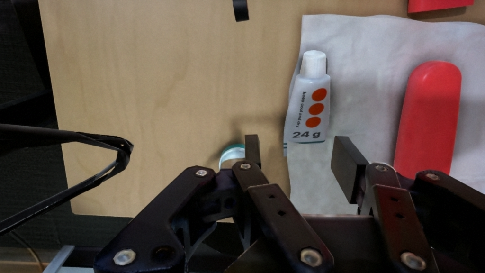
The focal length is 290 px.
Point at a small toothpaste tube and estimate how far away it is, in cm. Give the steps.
Pixel: (311, 91)
Opposite edges: (286, 113), (329, 117)
Span in pixels = √((329 − 286)² + (117 − 113)²) = 43 px
Real span ≈ 3.5 cm
Depth = focal length × real span / span in pixels = 290 × 3.5 / 43 = 23.6 cm
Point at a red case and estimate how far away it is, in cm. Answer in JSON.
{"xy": [434, 122], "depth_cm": 22.3}
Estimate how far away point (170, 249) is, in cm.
8.0
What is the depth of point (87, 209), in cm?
27.4
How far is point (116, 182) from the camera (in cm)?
26.4
